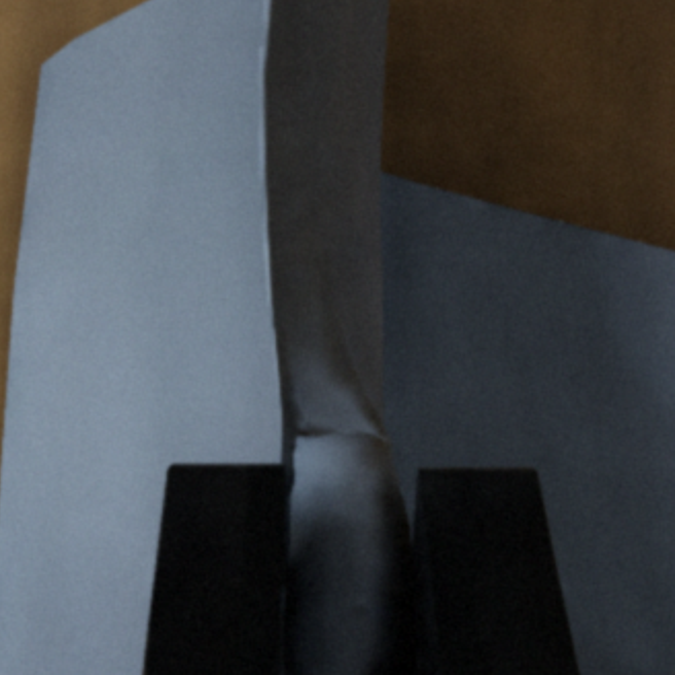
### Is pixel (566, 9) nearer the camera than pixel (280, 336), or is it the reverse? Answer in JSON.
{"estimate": "pixel (280, 336)"}

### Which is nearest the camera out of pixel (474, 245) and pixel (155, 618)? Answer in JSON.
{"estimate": "pixel (155, 618)"}

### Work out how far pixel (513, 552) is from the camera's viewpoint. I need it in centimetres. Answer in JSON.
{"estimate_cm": 10.6}

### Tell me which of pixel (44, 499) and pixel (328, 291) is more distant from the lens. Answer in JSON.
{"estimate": "pixel (44, 499)"}

